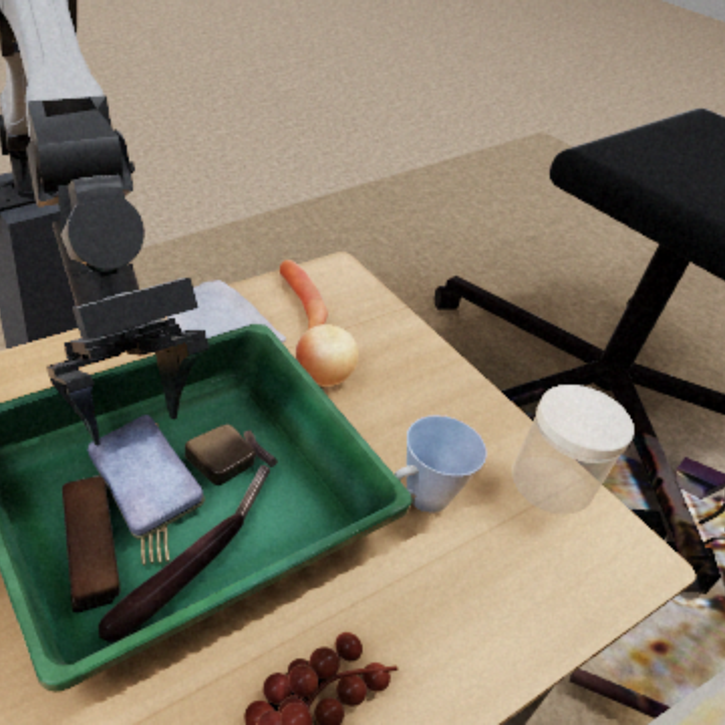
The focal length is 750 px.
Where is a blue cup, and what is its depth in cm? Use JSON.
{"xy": [452, 444], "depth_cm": 72.2}
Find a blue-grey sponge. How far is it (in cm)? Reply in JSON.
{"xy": [131, 464], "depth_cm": 70.3}
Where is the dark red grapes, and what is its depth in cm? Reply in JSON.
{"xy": [284, 685], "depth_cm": 56.5}
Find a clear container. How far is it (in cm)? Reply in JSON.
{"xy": [554, 490], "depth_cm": 70.7}
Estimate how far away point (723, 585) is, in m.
1.223
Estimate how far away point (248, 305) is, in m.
0.930
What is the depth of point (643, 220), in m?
1.179
